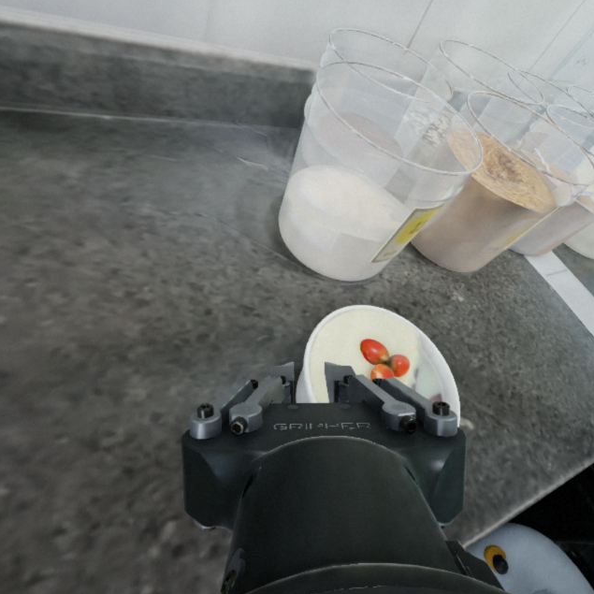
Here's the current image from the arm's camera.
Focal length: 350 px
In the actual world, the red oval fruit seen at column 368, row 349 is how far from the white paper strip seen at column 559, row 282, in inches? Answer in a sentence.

It's about 18.1 inches.

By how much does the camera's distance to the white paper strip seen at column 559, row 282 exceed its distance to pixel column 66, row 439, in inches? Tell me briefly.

Approximately 12.4 inches.

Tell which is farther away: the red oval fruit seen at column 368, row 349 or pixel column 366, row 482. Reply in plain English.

The red oval fruit seen at column 368, row 349, I'd say.

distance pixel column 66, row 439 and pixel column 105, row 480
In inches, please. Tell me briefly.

Close to 1.6 inches.

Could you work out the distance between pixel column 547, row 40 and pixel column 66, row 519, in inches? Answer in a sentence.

It's about 36.9 inches.

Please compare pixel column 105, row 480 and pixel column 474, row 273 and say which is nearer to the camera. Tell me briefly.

Pixel column 105, row 480, by the look of it.

